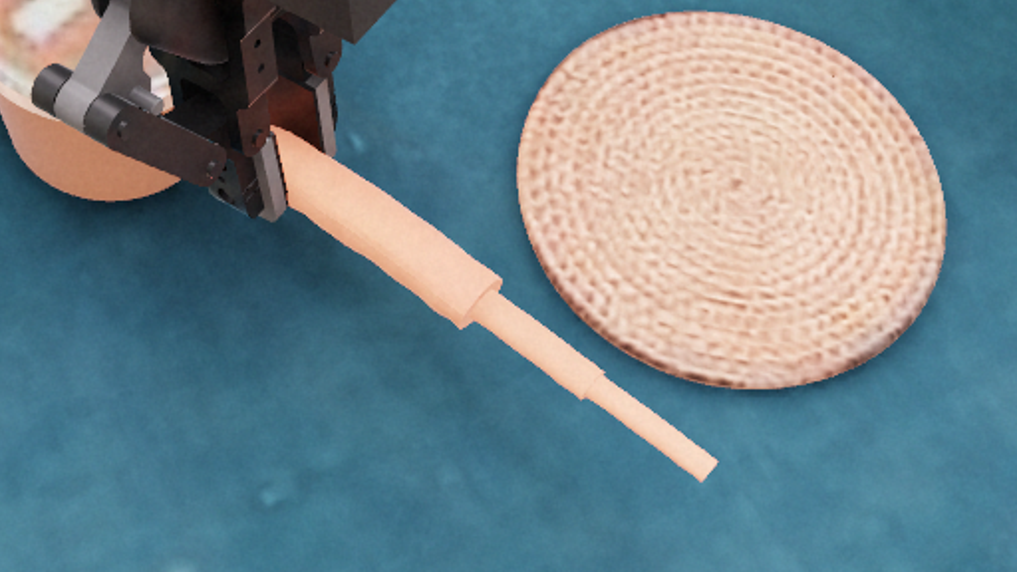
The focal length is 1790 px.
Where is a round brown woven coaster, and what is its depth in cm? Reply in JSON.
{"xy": [702, 147], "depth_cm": 67.6}
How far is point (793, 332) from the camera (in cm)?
64.5
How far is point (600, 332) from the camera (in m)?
0.637
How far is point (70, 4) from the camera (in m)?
0.593
